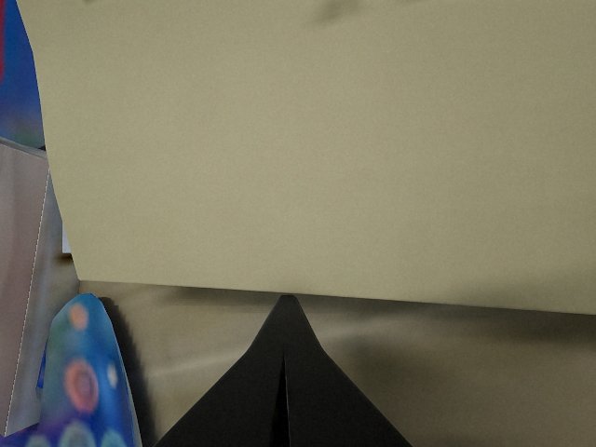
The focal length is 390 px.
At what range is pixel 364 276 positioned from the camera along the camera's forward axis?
98 millimetres

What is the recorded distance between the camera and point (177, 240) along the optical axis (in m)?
0.125

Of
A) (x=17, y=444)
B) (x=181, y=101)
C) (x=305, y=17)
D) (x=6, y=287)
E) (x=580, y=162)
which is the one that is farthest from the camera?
(x=17, y=444)

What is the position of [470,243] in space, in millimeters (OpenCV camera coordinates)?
(38, 4, 85)

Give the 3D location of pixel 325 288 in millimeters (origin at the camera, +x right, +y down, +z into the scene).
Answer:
(7, 17, 104)

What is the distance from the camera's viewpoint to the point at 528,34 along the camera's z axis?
73 millimetres

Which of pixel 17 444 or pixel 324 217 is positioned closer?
pixel 324 217

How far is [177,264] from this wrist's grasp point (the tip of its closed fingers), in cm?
4.0

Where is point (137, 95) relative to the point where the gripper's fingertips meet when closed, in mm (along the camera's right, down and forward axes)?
(-47, -65, 6)

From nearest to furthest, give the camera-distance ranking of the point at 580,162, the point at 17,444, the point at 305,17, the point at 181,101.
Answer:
the point at 580,162, the point at 305,17, the point at 181,101, the point at 17,444

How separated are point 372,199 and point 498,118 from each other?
31mm

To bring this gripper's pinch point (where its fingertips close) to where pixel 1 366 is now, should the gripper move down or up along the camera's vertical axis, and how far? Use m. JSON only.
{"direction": "down", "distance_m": 0.056}

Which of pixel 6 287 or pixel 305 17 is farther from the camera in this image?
pixel 6 287

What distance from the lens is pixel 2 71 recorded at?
0.230 metres

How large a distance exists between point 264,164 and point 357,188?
26 mm

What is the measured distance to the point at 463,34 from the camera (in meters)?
0.078

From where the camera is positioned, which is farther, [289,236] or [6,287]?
[6,287]

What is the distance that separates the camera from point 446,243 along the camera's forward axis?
8.7 cm

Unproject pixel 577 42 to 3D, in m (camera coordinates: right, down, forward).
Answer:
(0.050, -0.032, 0.070)

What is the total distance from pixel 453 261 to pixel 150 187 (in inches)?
3.62

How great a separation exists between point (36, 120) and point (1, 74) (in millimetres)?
35

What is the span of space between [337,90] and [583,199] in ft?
0.181

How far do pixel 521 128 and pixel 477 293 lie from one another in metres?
0.036

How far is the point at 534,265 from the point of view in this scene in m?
0.080

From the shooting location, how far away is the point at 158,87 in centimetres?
11.6

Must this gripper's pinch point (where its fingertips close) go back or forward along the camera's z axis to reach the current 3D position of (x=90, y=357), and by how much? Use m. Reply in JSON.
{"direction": "forward", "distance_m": 0.105}

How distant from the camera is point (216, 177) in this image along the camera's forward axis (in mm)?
112
